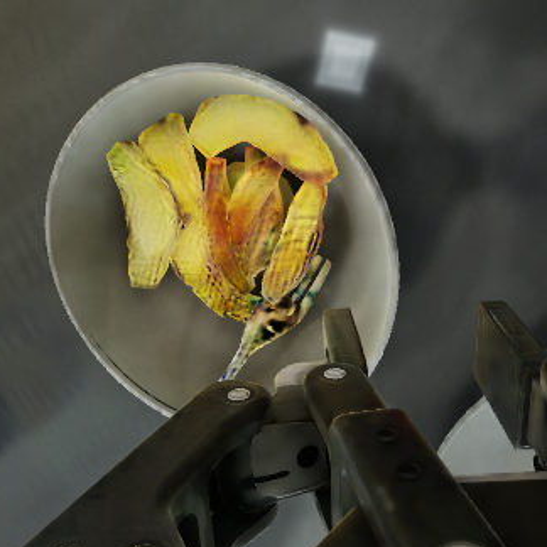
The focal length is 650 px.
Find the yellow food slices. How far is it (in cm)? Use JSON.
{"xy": [230, 235], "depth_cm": 27.0}
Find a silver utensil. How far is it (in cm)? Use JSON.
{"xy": [262, 324], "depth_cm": 27.2}
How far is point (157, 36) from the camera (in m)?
0.278
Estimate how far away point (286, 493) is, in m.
0.122
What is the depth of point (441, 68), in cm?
24.4
